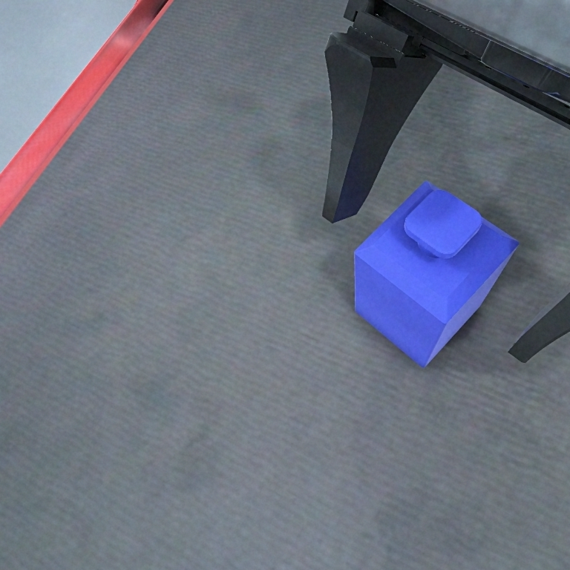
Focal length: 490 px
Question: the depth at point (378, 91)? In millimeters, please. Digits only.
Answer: 175

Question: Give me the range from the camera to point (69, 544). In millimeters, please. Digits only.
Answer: 236

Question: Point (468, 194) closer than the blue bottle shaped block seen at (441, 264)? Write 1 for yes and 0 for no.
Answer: 0

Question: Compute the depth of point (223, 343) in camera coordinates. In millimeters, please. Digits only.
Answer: 266

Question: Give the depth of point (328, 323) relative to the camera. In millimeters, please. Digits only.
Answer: 262

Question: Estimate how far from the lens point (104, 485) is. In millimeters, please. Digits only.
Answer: 244

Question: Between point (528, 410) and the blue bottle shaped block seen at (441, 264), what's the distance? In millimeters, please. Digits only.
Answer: 98

